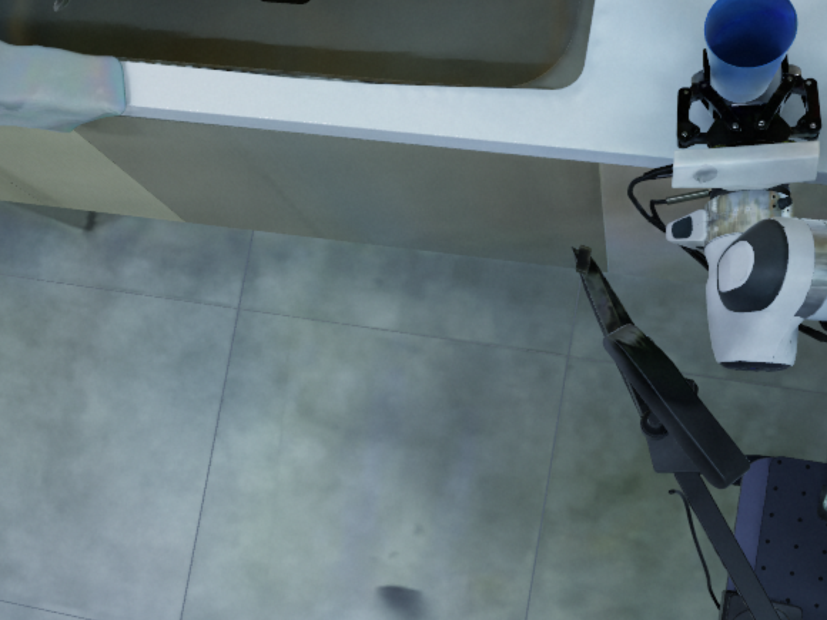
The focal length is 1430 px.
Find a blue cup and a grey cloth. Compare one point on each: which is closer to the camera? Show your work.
Blue cup: pixel (749, 20), depth: about 149.0 cm
Grey cloth: pixel (22, 79), depth: about 179.6 cm
Comparison: 149.0 < 179.6
Closer to the camera: blue cup
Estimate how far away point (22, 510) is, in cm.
265.1
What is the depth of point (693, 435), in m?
1.286
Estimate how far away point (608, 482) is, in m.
2.363
